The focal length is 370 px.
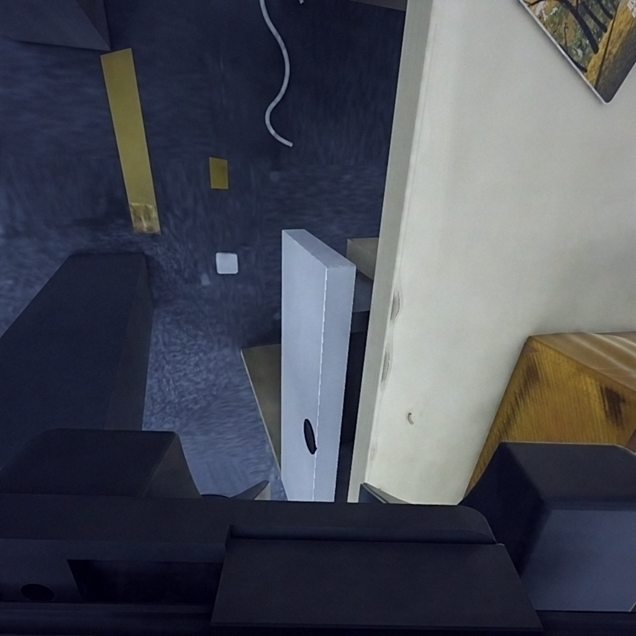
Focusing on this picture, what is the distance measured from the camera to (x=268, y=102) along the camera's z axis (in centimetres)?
75.9

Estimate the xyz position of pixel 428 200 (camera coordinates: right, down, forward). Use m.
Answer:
(0.044, -0.047, 0.145)

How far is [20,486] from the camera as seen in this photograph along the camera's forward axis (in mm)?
42

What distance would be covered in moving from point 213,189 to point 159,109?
17.1 cm

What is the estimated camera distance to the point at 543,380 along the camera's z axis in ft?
0.633

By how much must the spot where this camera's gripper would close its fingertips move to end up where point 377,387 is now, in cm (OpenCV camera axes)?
(3.1, -3.8, 2.7)

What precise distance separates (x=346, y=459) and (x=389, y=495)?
0.595ft

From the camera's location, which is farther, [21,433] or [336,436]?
[21,433]

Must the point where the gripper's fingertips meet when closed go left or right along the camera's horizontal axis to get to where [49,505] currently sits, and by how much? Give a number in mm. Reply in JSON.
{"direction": "left", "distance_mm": 27}

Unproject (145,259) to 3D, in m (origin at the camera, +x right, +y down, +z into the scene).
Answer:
(-0.377, -0.128, 0.797)

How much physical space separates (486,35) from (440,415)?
17.2cm

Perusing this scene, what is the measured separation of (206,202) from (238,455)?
0.766 meters

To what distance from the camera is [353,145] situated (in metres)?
0.857

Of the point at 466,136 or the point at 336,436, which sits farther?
the point at 336,436

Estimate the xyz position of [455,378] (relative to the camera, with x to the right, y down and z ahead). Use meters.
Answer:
(0.074, 0.033, 0.197)

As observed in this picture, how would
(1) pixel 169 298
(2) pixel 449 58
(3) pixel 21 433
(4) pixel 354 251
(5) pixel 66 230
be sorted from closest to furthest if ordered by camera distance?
1. (2) pixel 449 58
2. (4) pixel 354 251
3. (3) pixel 21 433
4. (5) pixel 66 230
5. (1) pixel 169 298

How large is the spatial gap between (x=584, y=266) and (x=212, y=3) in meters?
0.789

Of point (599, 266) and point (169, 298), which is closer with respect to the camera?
point (599, 266)

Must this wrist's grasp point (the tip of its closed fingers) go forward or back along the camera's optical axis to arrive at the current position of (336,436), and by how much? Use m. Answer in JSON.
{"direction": "forward", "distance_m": 0.059}

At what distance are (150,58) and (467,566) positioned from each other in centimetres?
86.2

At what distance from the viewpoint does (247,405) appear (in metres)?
1.073

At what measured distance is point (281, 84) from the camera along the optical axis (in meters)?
0.753

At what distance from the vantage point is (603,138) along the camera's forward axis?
0.162 m

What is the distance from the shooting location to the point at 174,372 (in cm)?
94.8

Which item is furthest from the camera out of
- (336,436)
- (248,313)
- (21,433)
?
(248,313)

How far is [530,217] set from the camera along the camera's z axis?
0.547 feet

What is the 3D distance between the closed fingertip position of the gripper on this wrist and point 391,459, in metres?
0.070
